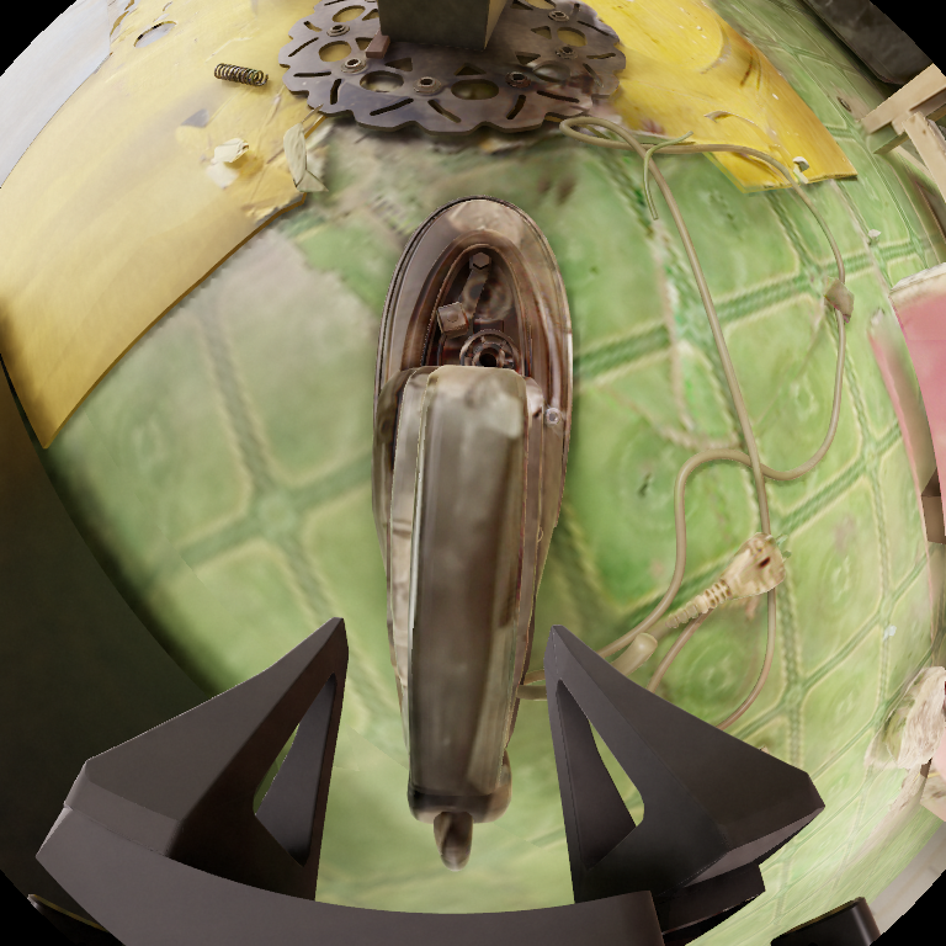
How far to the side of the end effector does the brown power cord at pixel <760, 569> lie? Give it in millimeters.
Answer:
Close to 176 mm to the right.
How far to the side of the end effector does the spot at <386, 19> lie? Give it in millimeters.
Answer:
Close to 47 mm to the left.
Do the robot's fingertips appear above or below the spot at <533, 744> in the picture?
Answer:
The robot's fingertips appear above the spot at <533, 744> in the picture.
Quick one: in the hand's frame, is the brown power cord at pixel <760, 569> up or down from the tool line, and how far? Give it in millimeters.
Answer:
Go 48 mm down.
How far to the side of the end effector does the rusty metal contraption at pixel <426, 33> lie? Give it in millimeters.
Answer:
Close to 18 mm to the left.
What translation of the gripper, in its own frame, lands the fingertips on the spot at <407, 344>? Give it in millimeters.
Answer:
Move the gripper 20 mm to the left, 63 mm up and 130 mm forward.
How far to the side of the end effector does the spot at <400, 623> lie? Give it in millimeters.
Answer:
Close to 21 mm to the left.
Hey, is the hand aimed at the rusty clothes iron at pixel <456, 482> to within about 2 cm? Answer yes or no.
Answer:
No.
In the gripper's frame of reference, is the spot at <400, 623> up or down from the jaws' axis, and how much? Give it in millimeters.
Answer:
The up/down move of the end effector in its own frame that lines it up with the spot at <400, 623> is 43 mm down.
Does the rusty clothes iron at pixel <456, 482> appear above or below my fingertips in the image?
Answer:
In the image, the rusty clothes iron at pixel <456, 482> is above the fingertips.
